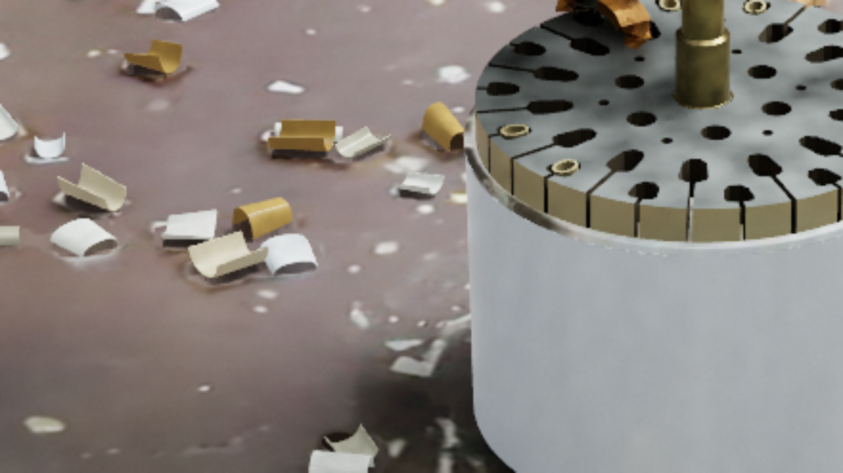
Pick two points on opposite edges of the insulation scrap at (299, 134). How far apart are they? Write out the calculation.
Real size ≈ 1.8 cm
Edge pixels: (279, 133), (334, 136)
Apparent size = √((334 − 279)² + (136 − 133)²) = 55 px
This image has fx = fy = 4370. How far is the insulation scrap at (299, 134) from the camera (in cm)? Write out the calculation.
Distance from the camera = focal length × real size ÷ apparent size = 4370 × 1.8 ÷ 55 = 143.0 cm
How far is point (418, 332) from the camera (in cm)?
127.6
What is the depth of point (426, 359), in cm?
126.2
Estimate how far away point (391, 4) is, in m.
1.476
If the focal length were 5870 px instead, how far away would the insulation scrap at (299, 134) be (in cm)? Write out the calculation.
Distance from the camera = focal length × real size ÷ apparent size = 5870 × 1.8 ÷ 55 = 192.1 cm
